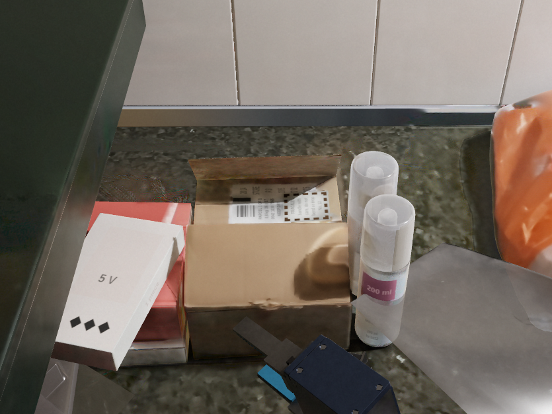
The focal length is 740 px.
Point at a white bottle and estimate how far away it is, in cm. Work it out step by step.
Location: (388, 286)
Edges: (359, 276), (407, 280)
Size in pixels = sqrt((407 - 359)**2 + (280 - 276)**2) = 48 px
Physical size ~ 5.1 cm
Distance from the camera = focal length * physical size / size in pixels = 740 * 5.1 / 48 = 78.6 cm
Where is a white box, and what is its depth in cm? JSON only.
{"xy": [131, 338], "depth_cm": 72.1}
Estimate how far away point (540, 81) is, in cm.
112.1
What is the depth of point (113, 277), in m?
0.751
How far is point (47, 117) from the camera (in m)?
0.708
